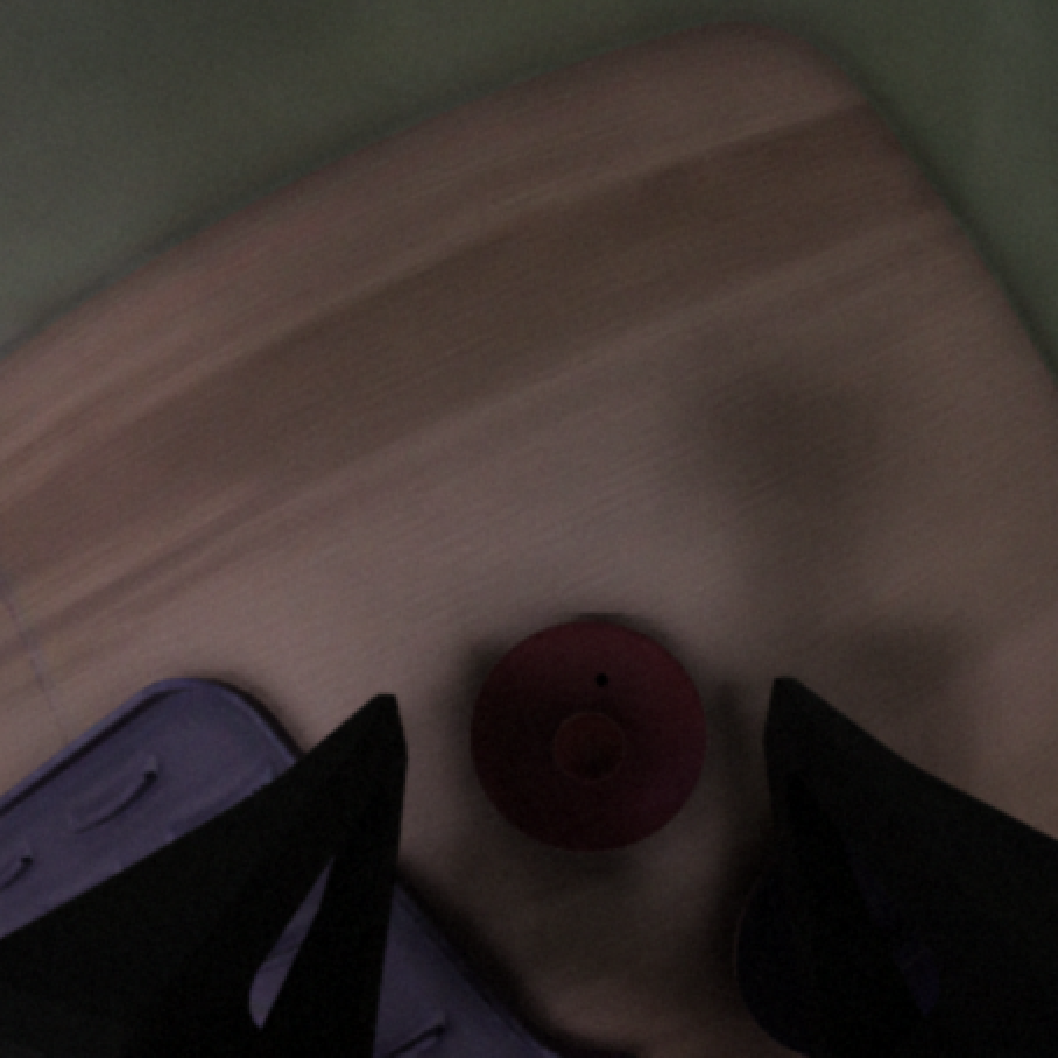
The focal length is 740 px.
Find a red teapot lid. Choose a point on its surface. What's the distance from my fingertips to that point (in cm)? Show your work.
Where the fingertips would meet: pixel (582, 719), depth ≈ 11.3 cm
Red teapot lid: pixel (583, 695), depth ≈ 13.3 cm
Ahead = object depth − fingertip depth = 13.3 − 11.3 = 2.0 cm
Right of the fingertips ≈ 0.0 cm
Down from the fingertips ≈ 0.1 cm
Distance = √(ahead² + right² + down²) = √(2.0² + 0.0² + 0.1²) = 2.0 cm
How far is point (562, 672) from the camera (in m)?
0.135
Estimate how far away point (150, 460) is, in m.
0.155
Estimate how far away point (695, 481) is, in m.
0.155
